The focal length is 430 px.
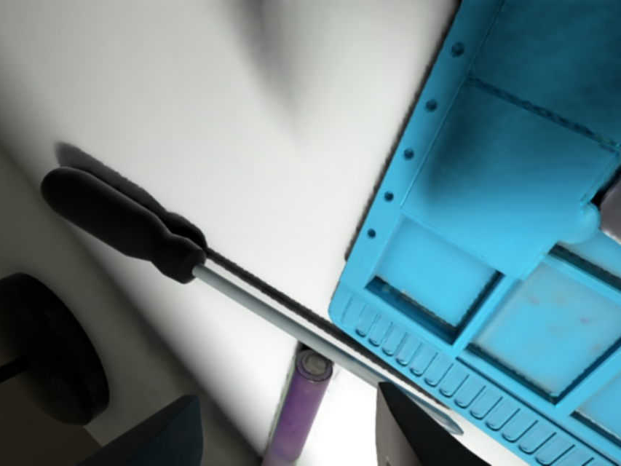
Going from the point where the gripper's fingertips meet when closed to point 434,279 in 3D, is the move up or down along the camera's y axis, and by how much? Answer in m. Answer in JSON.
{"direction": "up", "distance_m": 0.022}

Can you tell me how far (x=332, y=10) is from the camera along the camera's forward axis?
0.131 m

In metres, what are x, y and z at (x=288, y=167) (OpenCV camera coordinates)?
(-0.008, -0.025, 0.163)

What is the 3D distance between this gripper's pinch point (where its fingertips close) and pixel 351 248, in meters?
0.080

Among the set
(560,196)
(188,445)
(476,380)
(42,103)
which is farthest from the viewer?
(42,103)

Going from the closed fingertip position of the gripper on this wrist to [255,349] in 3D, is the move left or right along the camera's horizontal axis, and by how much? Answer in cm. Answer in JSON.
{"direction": "left", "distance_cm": 2.3}

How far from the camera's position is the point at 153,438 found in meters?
0.067

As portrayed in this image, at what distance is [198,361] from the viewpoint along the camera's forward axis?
251 millimetres

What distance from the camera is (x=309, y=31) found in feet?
0.453

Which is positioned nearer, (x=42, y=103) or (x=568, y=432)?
(x=568, y=432)

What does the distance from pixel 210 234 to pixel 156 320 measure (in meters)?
0.089

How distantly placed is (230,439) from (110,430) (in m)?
0.167

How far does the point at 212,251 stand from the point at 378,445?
139mm

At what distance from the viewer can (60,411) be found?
34.7 cm

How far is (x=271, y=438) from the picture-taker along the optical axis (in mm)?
212

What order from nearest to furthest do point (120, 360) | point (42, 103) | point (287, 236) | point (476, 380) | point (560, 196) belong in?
point (560, 196) < point (476, 380) < point (287, 236) < point (42, 103) < point (120, 360)

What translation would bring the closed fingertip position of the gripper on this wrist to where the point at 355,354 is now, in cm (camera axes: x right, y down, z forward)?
(2.4, 1.3, 9.0)

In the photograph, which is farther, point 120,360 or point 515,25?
point 120,360

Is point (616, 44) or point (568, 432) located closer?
point (616, 44)

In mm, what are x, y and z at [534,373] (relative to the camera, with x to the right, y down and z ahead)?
(72, 45, 136)

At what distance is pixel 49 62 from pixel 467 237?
22.0 centimetres

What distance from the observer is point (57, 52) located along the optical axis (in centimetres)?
21.4

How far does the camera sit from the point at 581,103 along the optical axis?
9.5cm

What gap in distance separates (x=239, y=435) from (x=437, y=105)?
22.4 cm

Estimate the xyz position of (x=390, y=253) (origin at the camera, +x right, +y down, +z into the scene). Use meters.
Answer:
(0.028, 0.007, 0.149)

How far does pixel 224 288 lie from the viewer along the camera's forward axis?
19.1 centimetres

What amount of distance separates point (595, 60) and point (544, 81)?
0.033ft
